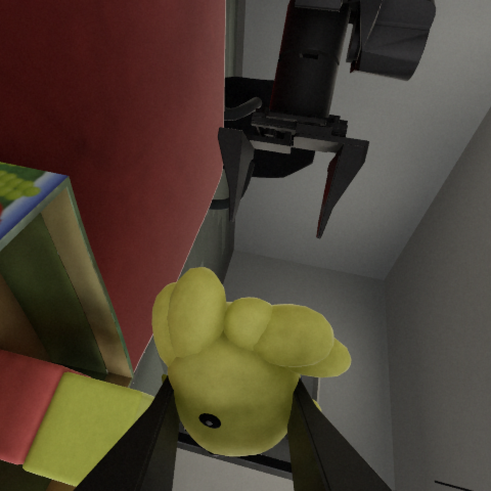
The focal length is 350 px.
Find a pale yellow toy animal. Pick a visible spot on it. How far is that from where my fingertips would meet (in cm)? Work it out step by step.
Where the fingertips would meet: at (235, 373), depth ≈ 15.7 cm
Pale yellow toy animal: at (213, 340), depth ≈ 12.7 cm
Ahead = object depth - fingertip depth = 12.7 - 15.7 = -3.0 cm
Right of the fingertips ≈ -0.8 cm
Down from the fingertips ≈ -2.3 cm
Distance = √(ahead² + right² + down²) = √((-3.0)² + (-0.8)² + (-2.3)²) = 3.9 cm
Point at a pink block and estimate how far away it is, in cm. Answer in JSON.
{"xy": [5, 414], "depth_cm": 23.4}
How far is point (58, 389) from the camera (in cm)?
24.3
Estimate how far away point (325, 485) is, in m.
0.10
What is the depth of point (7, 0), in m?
0.22
